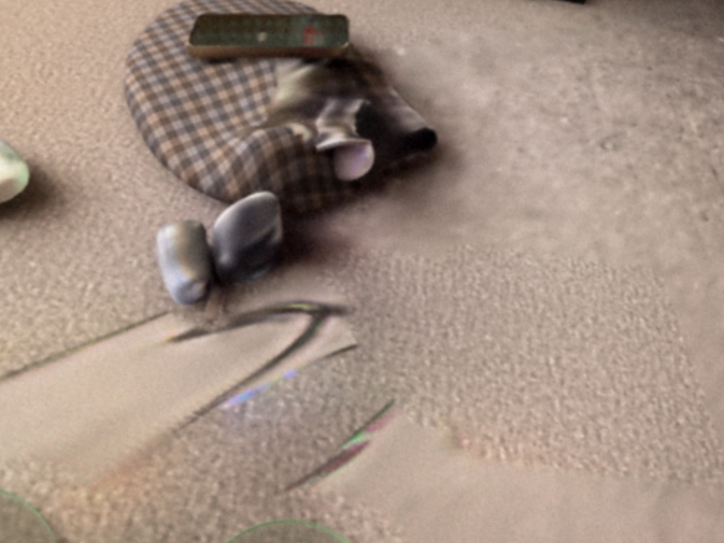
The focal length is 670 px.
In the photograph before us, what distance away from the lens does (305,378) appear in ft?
1.471

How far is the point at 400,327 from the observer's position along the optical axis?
49.2 cm

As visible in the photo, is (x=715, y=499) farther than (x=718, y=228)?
No

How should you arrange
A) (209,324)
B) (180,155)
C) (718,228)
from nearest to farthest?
1. (209,324)
2. (180,155)
3. (718,228)

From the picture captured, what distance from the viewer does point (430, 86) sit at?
2.399ft

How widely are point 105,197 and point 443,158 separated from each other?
0.308m

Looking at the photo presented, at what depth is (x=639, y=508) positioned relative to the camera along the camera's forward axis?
420 mm

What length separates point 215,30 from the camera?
24.54 inches

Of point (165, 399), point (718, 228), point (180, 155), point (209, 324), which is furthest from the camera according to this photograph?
point (718, 228)

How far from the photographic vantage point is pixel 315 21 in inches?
25.20

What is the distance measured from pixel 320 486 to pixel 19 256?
0.279 m

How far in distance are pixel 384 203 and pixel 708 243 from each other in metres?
0.294

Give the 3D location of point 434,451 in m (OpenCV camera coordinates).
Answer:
(0.046, 0.114, 0.426)

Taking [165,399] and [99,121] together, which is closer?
[165,399]

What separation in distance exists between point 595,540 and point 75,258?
0.401 m

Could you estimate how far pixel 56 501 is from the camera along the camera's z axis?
36.8cm

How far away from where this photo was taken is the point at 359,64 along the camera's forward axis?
0.653m

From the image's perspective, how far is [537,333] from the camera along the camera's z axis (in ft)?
1.669

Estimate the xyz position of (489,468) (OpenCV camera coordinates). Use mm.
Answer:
(80, 124, 423)

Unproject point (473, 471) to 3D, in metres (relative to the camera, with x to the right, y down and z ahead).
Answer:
(0.069, 0.125, 0.420)

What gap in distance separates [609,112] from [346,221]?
36.2 cm

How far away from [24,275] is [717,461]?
19.49 inches

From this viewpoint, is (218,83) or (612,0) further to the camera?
(612,0)
